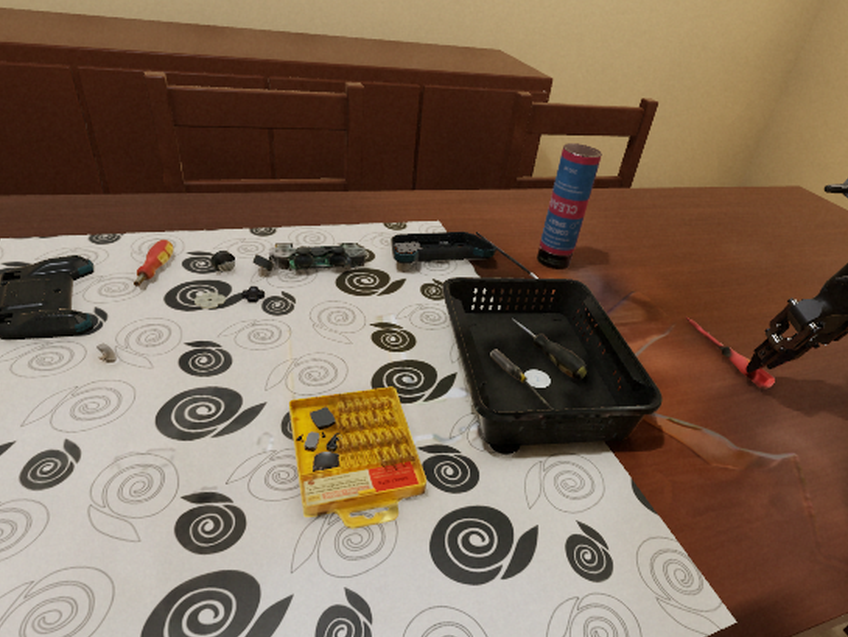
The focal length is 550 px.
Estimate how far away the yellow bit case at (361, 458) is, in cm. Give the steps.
True size ≈ 10.7 cm
Endpoints: (297, 467), (416, 451)
Apparent size = √((416 − 297)² + (467 − 451)²) = 120 px
Depth = focal length × true size ÷ apparent size = 550 × 10.7 ÷ 120 = 49.0 cm
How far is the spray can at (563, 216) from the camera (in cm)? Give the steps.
True size ≈ 18.2 cm
Endpoints: (549, 267), (584, 145)
Apparent size = √((584 − 549)² + (267 − 145)²) = 127 px
Depth = focal length × true size ÷ apparent size = 550 × 18.2 ÷ 127 = 78.8 cm
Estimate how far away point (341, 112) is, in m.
1.128
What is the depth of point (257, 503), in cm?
45.7
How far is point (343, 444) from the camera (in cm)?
50.5
